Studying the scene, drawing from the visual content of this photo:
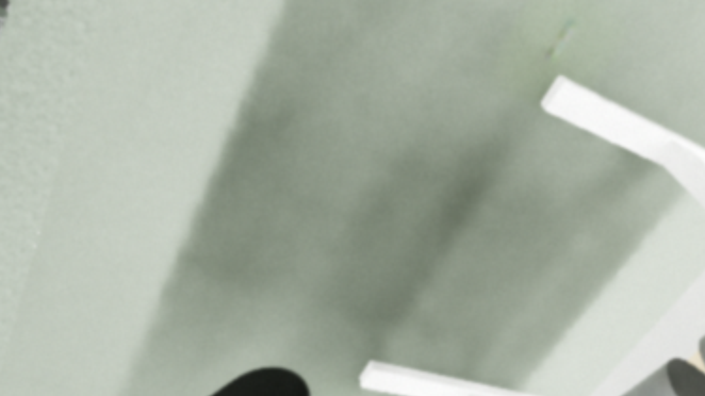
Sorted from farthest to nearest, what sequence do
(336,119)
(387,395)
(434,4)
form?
(387,395) > (336,119) > (434,4)

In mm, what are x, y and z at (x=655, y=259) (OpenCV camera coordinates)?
(620, 125, 1247)

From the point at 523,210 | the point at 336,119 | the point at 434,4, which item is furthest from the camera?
the point at 523,210

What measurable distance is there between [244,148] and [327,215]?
18.4cm

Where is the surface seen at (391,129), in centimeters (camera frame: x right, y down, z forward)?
(6.3, -10.8, 101.4)

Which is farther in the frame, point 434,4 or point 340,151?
point 340,151

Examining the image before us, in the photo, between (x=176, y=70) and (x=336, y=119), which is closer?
(x=176, y=70)

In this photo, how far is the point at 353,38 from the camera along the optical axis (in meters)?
0.927

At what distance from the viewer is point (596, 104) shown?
995mm

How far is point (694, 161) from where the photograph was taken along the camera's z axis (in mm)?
991

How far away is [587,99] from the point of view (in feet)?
3.241

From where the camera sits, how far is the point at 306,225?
1098 mm

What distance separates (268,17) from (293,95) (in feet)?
0.386

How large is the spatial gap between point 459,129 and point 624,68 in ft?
0.937

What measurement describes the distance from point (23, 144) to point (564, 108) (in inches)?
31.54

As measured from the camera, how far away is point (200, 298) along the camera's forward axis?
115.9 centimetres

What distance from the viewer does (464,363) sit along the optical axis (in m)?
1.347

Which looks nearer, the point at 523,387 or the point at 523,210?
the point at 523,210

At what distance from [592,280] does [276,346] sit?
0.648 m

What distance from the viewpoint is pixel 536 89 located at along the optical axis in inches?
39.47

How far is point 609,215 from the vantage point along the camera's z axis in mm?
1167

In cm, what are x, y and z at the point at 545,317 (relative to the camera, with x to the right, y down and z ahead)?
(40.7, 25.2, 130.1)

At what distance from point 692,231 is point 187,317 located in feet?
3.242
